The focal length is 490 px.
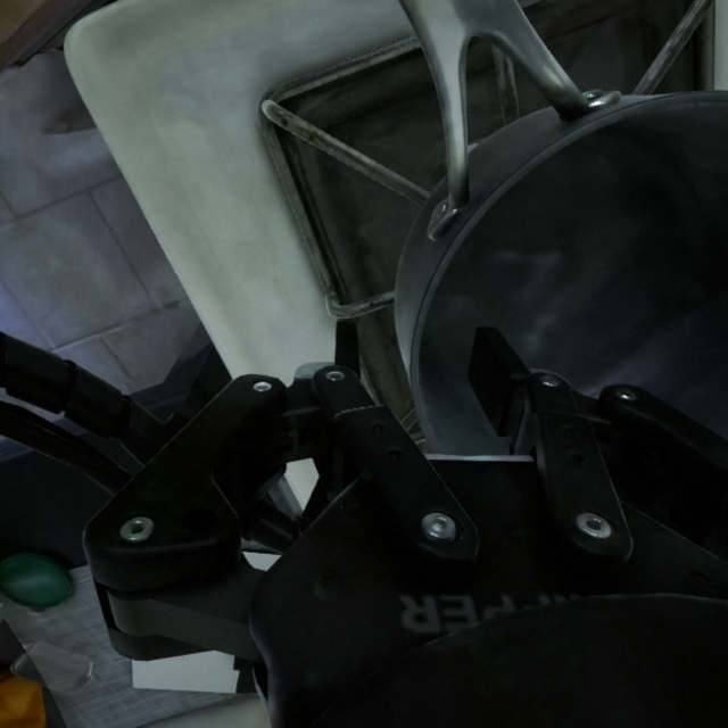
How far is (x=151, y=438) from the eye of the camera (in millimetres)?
121

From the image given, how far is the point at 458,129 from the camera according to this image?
136mm

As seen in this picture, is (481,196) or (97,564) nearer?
(97,564)

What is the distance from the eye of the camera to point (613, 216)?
23.3cm

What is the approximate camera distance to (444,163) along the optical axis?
27.2 centimetres

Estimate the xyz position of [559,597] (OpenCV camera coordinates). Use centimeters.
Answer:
(3.0, 3.6, 7.4)

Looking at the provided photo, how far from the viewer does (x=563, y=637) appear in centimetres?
4.2

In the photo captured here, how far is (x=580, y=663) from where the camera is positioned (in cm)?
4.0

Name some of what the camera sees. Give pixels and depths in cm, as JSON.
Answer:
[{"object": "clear plastic container", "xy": [58, 661], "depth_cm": 64.5}, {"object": "grate", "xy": [366, 164], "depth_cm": 21.9}, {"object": "green oval disc", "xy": [42, 585], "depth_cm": 60.6}]

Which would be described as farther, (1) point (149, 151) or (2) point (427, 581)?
(1) point (149, 151)

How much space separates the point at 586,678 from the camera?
3.9 centimetres

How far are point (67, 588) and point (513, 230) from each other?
679 mm

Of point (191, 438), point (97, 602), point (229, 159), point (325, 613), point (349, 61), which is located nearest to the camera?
point (325, 613)

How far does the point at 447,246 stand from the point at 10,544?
2.187 ft

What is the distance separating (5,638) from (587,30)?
0.905 m

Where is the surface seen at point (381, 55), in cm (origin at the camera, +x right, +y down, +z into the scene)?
(0.8, -14.3, 22.5)

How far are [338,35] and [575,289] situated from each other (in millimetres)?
167

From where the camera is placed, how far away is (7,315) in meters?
1.211
